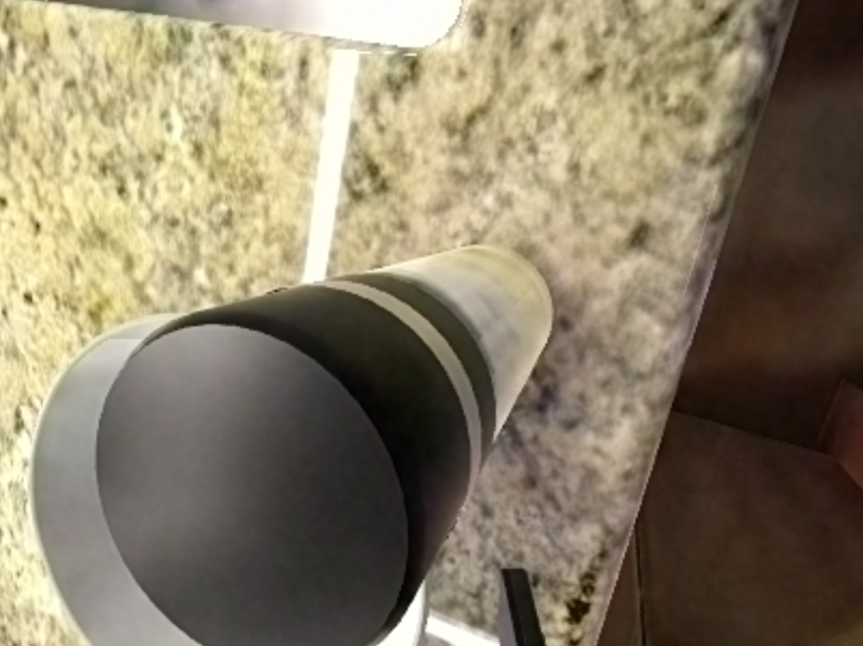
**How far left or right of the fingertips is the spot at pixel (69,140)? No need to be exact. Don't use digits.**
left: fifteen centimetres

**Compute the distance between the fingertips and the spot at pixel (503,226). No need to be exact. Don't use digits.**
eleven centimetres

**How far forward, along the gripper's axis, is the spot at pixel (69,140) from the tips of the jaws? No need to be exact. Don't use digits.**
twelve centimetres

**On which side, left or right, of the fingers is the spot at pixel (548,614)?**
right

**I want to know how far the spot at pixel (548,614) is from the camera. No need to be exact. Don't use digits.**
twenty centimetres

